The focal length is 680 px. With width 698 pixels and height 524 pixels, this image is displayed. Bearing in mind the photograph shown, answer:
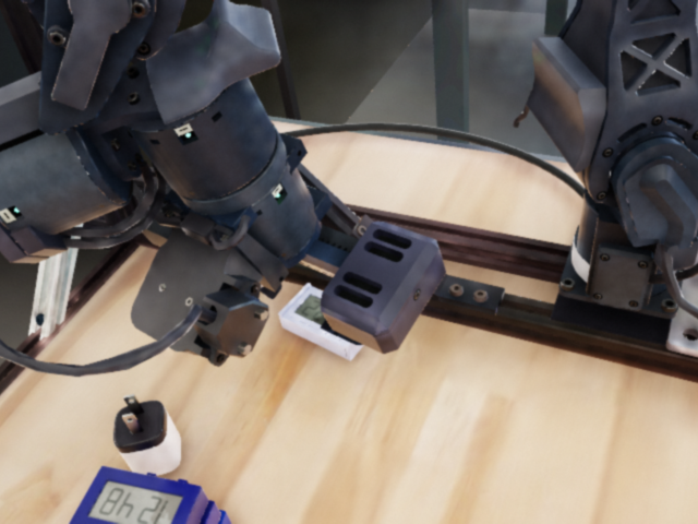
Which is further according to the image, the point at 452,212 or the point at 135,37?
the point at 452,212

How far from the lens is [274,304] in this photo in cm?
48.3

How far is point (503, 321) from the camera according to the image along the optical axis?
0.426 metres

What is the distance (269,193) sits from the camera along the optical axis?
31.7cm

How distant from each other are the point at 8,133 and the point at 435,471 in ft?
0.884

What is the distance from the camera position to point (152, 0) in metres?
0.230

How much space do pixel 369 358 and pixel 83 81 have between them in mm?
257

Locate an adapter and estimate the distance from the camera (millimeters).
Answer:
(155, 432), 373 millimeters

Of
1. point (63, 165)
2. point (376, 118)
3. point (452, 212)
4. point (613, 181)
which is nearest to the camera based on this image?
point (63, 165)

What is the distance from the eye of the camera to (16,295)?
1.860 meters

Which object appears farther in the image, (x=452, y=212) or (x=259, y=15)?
(x=452, y=212)

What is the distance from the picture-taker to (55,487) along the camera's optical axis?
1.302 feet

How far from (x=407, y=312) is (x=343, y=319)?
31 millimetres

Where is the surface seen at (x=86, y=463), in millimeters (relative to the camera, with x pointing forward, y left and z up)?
(406, 157, -121)

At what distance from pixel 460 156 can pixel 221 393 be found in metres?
0.290

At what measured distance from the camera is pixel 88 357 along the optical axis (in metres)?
0.468

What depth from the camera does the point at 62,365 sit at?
0.254 m

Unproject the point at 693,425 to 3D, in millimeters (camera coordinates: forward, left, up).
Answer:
(375, -189, -90)
